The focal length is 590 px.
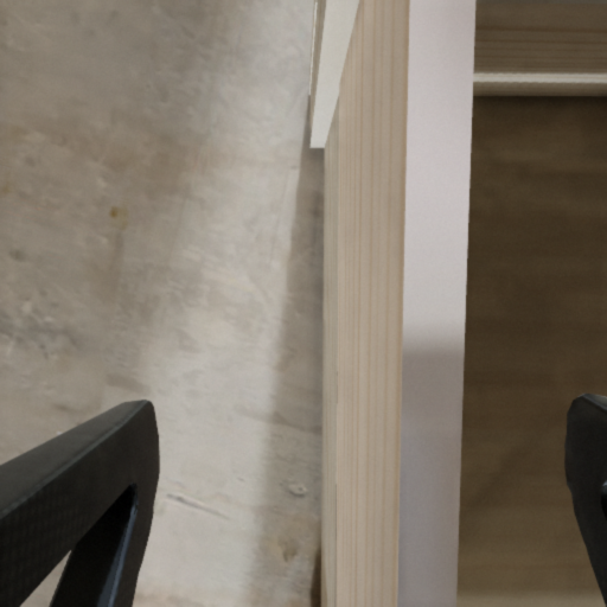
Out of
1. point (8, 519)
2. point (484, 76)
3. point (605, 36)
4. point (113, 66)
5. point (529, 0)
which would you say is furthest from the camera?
point (113, 66)

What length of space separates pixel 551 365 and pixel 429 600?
25.1 cm

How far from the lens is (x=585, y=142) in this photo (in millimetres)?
281

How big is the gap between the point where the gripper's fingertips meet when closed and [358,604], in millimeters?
37

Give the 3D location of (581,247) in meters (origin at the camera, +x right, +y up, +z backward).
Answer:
(0.135, 0.027, -0.286)

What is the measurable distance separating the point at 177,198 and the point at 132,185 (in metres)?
0.023

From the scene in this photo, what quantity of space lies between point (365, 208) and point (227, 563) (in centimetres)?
26.4

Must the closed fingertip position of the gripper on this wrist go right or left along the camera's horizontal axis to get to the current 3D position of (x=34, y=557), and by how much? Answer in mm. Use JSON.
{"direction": "left", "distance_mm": 36}

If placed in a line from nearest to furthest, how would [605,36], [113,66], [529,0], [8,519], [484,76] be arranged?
[8,519] → [529,0] → [605,36] → [484,76] → [113,66]

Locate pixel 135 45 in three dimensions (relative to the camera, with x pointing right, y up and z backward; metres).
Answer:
(-0.079, 0.122, -0.279)

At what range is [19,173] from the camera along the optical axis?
11.23 inches

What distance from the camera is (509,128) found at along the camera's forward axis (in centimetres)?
28.0

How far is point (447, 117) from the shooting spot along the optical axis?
60mm

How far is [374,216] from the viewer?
3.42 inches

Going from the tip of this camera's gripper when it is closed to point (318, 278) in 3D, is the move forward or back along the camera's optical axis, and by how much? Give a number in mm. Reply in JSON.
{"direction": "forward", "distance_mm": 191}

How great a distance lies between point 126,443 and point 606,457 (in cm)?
7.0

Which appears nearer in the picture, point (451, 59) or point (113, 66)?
point (451, 59)

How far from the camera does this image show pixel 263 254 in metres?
0.290

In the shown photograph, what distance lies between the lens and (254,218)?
0.946 ft

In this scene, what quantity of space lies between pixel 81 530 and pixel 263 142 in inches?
9.45

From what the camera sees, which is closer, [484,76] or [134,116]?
[484,76]

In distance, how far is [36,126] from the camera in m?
0.283

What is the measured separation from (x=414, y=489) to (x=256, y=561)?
10.66 inches

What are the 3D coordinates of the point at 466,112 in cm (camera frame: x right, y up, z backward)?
(1.7, 2.0, -6.0)

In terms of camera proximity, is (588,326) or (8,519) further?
(588,326)

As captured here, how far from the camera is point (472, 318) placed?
0.952 ft

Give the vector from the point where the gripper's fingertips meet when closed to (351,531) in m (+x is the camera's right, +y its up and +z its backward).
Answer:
(0.000, -0.028, -0.025)
